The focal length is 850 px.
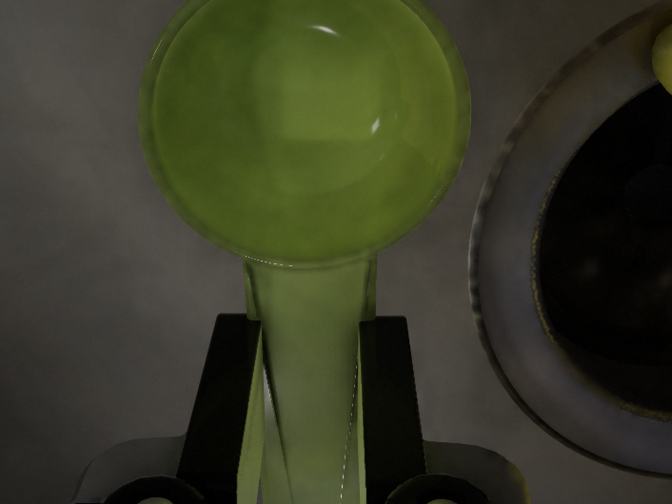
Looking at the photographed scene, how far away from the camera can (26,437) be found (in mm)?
205

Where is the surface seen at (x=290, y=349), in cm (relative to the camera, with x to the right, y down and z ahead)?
(-0.7, 1.4, 12.5)

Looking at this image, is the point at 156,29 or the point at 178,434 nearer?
the point at 156,29

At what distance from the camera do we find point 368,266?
11.9cm

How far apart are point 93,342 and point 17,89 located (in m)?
0.060

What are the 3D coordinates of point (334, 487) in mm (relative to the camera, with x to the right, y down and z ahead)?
(0, 39, 140)

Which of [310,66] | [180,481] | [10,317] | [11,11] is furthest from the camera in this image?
[10,317]

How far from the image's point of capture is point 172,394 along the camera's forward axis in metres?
0.203

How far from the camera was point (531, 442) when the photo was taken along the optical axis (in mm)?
213

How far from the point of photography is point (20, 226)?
188mm

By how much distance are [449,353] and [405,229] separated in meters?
0.094

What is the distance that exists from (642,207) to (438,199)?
151mm

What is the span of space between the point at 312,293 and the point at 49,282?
95 mm

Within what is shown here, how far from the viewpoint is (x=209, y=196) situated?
0.119 metres

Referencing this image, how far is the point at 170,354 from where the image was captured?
0.655ft

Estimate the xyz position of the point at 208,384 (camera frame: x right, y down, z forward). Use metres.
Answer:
(-0.016, 0.017, 0.109)

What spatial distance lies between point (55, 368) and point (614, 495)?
0.144 m

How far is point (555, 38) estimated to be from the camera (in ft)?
0.586

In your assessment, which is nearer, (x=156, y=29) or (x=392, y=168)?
(x=392, y=168)

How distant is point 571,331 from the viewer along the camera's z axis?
237 mm

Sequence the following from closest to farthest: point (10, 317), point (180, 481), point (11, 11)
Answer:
point (180, 481)
point (11, 11)
point (10, 317)

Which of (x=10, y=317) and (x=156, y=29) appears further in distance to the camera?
(x=10, y=317)

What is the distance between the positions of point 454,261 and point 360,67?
85mm
